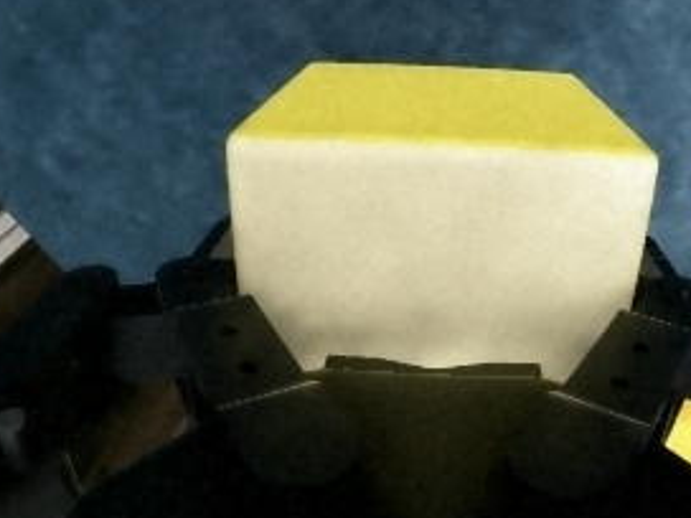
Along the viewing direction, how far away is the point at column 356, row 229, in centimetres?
about 10.6 cm

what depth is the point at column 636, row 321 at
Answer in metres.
about 0.085 m

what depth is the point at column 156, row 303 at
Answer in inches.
about 4.4 in

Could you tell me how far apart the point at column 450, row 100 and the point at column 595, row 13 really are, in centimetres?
about 12.4 cm

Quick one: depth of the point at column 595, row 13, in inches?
about 8.2 in

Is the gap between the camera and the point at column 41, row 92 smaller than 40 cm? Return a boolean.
true

